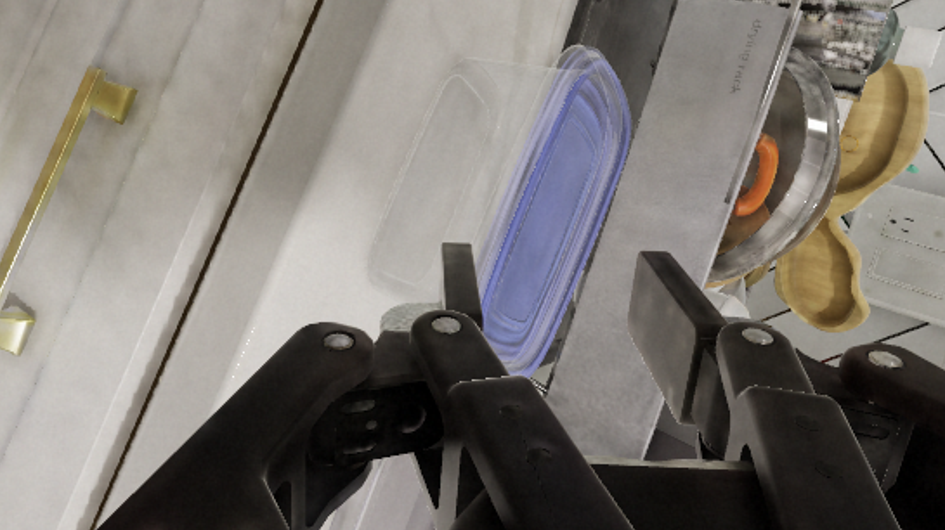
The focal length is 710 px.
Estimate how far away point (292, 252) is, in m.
0.297
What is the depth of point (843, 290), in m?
0.590
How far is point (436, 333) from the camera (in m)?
0.119
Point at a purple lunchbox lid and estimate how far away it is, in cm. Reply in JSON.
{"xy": [521, 241], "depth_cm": 32.2}
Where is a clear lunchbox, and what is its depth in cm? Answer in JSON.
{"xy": [495, 125], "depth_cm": 32.0}
